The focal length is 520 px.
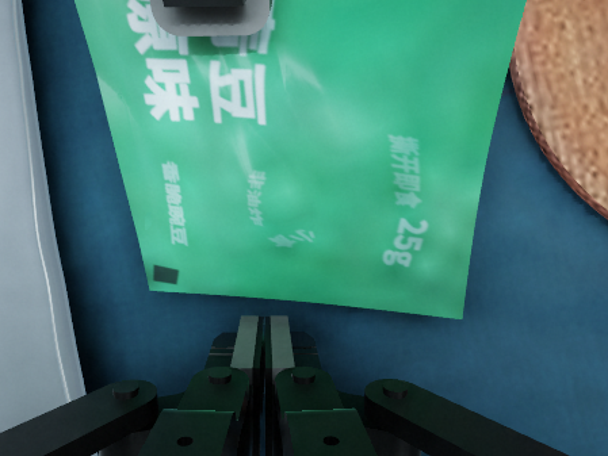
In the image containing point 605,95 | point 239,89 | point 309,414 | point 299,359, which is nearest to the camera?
point 309,414

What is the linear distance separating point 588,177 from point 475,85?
0.067m

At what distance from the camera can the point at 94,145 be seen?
165 mm

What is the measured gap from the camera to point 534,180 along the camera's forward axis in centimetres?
16.0

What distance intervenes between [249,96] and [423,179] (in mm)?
43

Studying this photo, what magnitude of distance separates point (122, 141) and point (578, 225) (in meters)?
0.131

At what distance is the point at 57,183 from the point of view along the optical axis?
6.46 inches

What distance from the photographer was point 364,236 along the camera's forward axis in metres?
0.129

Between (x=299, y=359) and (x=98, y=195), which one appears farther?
(x=98, y=195)

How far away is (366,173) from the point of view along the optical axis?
118mm

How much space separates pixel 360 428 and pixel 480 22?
0.246 feet

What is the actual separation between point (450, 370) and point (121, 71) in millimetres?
122

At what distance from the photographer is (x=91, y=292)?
16.2 centimetres

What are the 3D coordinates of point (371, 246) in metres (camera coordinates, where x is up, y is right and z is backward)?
(-0.005, 0.017, -0.131)

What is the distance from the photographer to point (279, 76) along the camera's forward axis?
0.353ft

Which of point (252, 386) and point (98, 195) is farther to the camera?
point (98, 195)

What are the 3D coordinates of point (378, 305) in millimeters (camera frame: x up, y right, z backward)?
(-21, 20, -143)

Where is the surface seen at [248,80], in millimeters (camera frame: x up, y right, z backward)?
(31, -12, -109)

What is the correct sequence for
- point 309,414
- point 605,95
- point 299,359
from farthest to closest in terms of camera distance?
point 605,95 → point 299,359 → point 309,414

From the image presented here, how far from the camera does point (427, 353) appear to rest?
15.8 cm

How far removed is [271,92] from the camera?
4.31 inches

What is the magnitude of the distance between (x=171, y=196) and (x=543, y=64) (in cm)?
11.3

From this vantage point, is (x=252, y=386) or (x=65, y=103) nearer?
(x=252, y=386)
